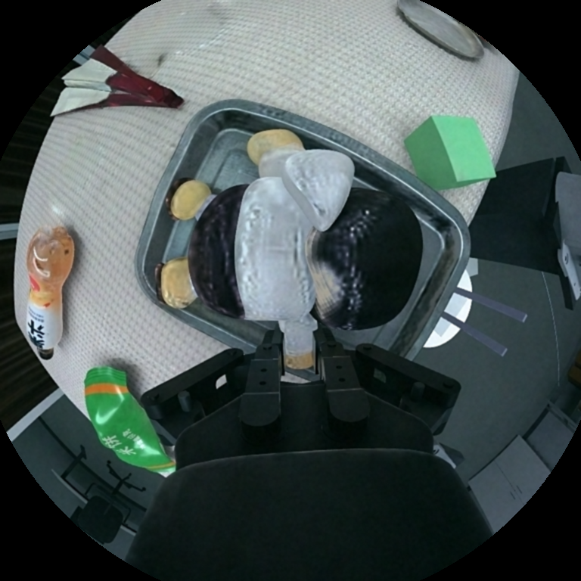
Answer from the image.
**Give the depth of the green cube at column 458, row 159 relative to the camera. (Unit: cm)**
About 9.8 cm

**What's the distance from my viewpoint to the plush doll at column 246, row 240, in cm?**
About 9.7 cm

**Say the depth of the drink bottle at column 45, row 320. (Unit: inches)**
About 5.8 in

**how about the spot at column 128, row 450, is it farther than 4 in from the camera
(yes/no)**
Yes

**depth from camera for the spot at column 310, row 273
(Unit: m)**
About 0.104 m

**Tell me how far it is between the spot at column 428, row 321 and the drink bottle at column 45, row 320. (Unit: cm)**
About 42.0 cm

